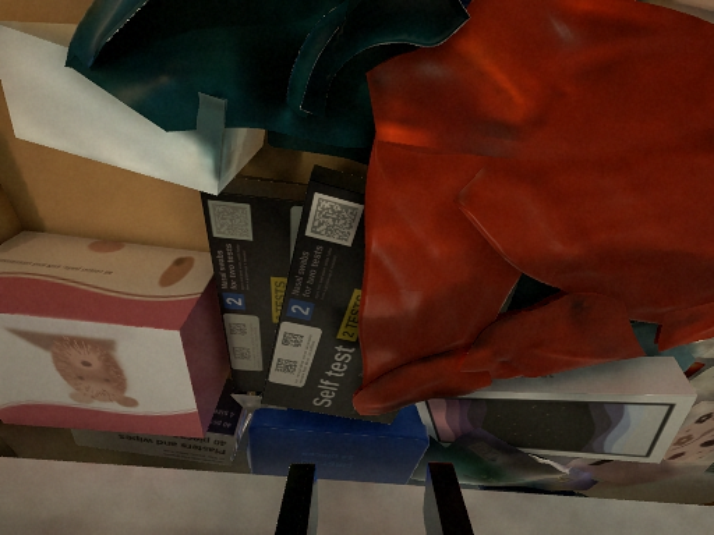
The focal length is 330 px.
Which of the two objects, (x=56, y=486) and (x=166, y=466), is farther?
(x=166, y=466)

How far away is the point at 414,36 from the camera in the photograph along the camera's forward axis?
103mm

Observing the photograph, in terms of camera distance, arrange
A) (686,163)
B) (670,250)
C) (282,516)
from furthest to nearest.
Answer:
(670,250) → (686,163) → (282,516)

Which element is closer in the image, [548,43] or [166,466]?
[548,43]

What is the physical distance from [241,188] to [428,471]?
15.7 cm

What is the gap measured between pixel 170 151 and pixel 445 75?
0.105m

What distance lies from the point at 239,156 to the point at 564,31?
0.436 feet

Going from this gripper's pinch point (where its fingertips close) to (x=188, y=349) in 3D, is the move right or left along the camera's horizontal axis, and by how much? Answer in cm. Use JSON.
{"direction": "left", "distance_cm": 10.1}

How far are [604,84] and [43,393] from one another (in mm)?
335

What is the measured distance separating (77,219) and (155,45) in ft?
0.572

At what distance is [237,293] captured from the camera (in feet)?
0.704

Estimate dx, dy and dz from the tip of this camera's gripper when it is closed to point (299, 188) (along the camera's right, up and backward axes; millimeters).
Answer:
(-37, 109, -92)

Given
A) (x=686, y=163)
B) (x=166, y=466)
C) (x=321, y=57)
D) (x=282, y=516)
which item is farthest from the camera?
(x=166, y=466)

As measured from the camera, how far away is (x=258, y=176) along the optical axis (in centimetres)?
20.6

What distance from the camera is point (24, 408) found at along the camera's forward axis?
21.8 cm

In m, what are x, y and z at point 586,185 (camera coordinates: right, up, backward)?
(0.100, 0.036, -0.144)

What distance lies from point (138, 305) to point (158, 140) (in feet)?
0.349

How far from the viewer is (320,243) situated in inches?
6.47

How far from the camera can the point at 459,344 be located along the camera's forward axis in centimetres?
20.4

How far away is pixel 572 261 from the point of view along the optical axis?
0.552 feet

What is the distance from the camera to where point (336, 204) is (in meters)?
0.152

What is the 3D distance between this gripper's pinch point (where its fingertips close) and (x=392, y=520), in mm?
166

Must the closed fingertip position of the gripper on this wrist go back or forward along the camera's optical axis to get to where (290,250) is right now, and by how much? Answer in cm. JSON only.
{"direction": "forward", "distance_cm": 9.8}

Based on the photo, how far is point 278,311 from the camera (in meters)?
0.224

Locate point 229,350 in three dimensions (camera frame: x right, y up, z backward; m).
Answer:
(-0.096, -0.062, -0.248)

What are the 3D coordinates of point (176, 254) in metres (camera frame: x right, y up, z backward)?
(-0.125, 0.009, -0.229)

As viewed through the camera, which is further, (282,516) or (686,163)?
(686,163)
